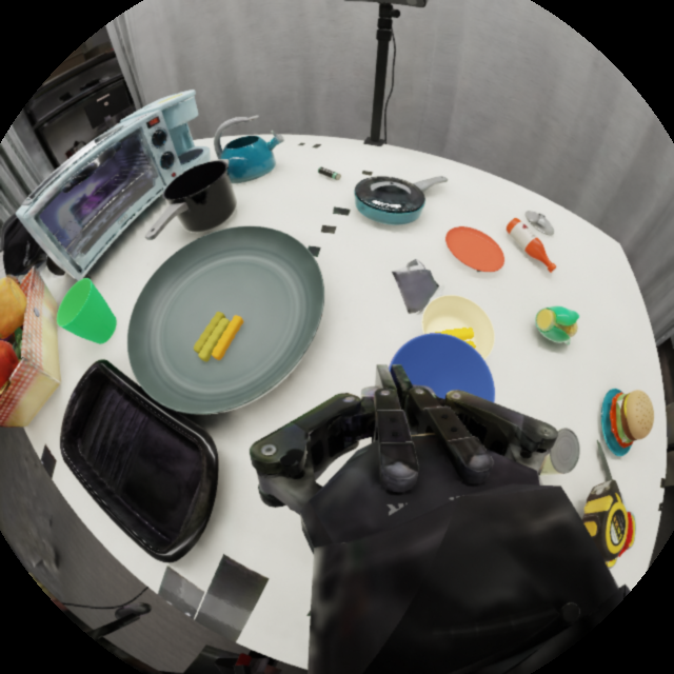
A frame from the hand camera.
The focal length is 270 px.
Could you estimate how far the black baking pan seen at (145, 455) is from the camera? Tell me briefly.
22.2cm from the camera.
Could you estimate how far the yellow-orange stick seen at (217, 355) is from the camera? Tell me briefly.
26.1cm from the camera.
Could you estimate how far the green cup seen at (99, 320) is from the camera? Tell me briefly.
26.1cm from the camera.
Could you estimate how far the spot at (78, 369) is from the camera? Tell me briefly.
27.2cm from the camera.
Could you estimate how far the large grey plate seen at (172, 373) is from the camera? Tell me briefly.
26.2cm from the camera.
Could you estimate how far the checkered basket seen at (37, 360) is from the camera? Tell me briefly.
20.8cm from the camera.
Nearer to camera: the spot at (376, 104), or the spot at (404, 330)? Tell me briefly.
That would be the spot at (404, 330).
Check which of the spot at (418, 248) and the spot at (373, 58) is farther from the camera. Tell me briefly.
It's the spot at (373, 58).
